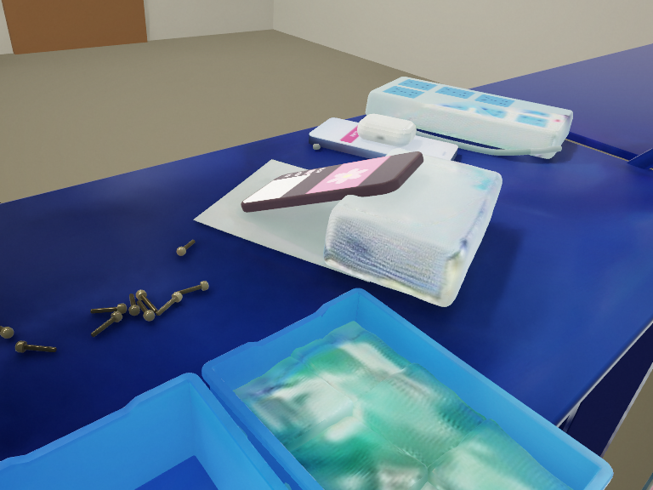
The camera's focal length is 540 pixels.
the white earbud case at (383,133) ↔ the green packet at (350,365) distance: 34 centimeters
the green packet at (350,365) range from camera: 25 centimeters
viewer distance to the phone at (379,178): 37 centimeters
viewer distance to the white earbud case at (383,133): 54 centimeters
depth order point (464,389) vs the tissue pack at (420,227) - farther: the tissue pack at (420,227)
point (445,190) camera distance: 39 centimeters
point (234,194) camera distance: 45 centimeters
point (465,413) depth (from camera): 23 centimeters
